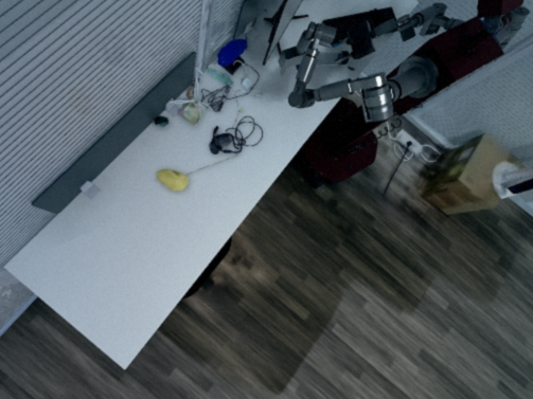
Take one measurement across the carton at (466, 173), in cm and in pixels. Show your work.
Physical span: about 55.0 cm
Opposite edges: (440, 153), (501, 200)
Span in pixels = sqrt((501 - 440)^2 + (200 - 153)^2) = 77 px
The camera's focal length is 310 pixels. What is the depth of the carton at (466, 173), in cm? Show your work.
Depth = focal length * physical span / span in pixels = 310 * 55.0 / 77 = 221.4 cm
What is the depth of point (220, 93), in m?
1.483
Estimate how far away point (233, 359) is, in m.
1.970
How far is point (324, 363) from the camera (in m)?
2.060
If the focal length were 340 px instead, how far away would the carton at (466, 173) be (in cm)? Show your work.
Depth = focal length * physical span / span in pixels = 340 * 55.0 / 77 = 242.9 cm
